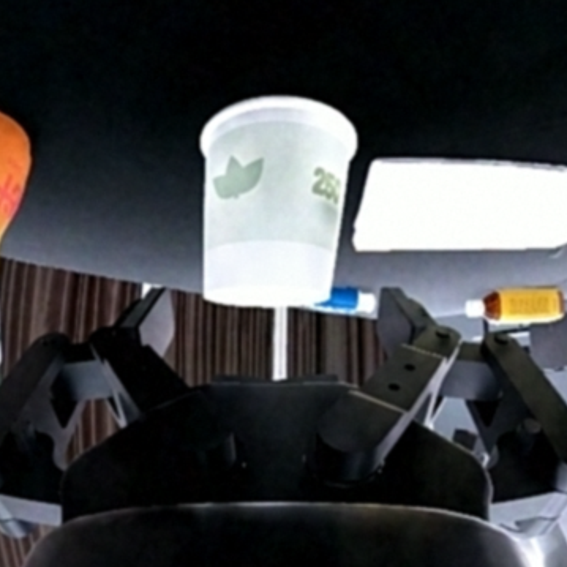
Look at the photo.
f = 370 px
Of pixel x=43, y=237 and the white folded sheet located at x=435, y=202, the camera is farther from pixel x=43, y=237.
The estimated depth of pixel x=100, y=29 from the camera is 3.5 inches.
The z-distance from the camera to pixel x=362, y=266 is 15.9 inches.
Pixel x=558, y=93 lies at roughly 4.3 inches from the camera.
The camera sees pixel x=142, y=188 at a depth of 8.2 inches.
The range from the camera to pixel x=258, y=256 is 5.2 inches.
